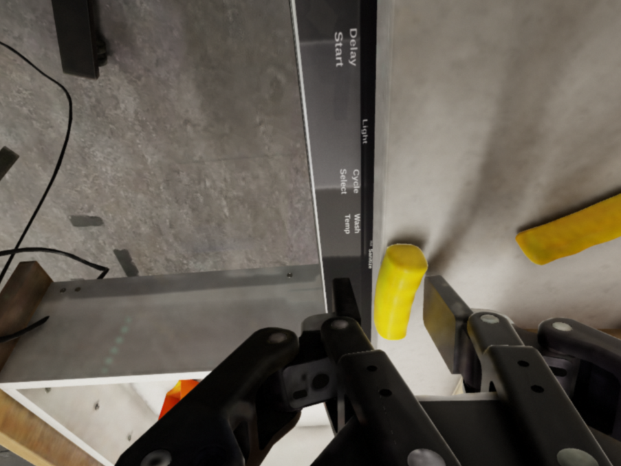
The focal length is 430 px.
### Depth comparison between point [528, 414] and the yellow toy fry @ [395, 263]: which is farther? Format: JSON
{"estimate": "yellow toy fry @ [395, 263]"}

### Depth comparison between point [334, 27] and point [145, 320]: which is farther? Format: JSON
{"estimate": "point [145, 320]"}

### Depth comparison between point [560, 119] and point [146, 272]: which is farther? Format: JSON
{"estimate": "point [146, 272]"}

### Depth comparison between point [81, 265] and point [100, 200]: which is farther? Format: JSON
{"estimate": "point [81, 265]"}

